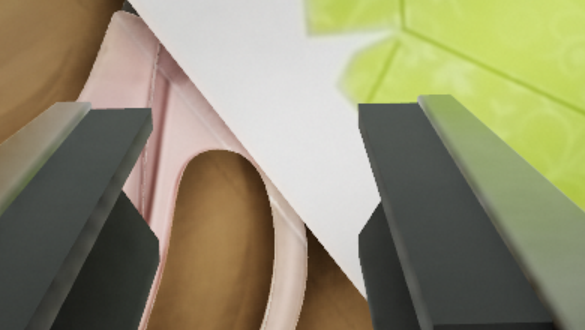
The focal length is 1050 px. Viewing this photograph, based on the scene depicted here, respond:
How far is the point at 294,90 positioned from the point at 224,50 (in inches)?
0.64

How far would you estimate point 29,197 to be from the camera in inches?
3.68

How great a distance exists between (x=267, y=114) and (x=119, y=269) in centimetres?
9.8

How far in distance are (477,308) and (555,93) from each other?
0.510ft

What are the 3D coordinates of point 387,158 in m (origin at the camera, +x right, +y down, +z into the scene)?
(0.009, -0.001, 0.104)

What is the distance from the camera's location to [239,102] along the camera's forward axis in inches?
8.20

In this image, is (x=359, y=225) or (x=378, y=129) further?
(x=359, y=225)

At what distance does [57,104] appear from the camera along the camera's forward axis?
12.8cm

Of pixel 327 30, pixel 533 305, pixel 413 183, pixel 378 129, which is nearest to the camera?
pixel 533 305

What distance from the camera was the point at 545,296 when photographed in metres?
0.067

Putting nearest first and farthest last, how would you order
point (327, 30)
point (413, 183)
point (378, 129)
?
point (413, 183) → point (378, 129) → point (327, 30)

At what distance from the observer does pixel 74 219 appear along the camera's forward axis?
0.087 m

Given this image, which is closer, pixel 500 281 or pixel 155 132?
pixel 500 281

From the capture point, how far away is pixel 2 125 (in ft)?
0.736

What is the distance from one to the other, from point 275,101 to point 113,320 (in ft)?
0.357

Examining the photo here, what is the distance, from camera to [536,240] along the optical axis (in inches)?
3.03

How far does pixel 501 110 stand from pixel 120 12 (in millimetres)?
80

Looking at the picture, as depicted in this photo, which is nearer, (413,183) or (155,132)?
(413,183)

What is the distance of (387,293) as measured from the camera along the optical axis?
0.359 ft

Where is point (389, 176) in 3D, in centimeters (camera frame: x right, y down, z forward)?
(0.9, 0.1, 9.8)

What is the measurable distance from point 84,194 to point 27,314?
27 mm

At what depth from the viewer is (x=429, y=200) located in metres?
0.090

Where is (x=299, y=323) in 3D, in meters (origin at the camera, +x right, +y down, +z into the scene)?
(0.002, 0.035, 0.231)
